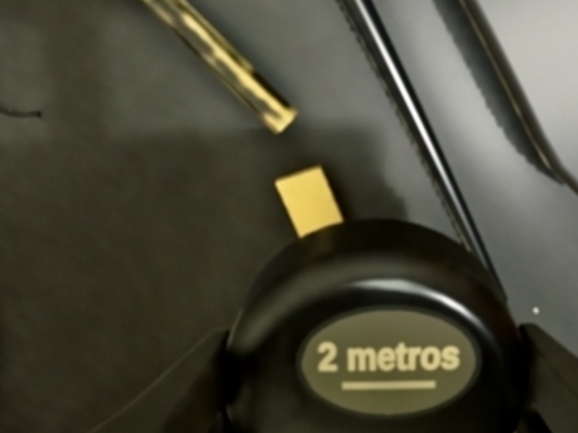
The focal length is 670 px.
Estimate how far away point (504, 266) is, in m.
0.17
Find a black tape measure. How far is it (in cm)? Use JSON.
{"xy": [393, 408], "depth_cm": 10.3}
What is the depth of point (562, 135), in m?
0.14
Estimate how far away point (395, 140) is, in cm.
15.4
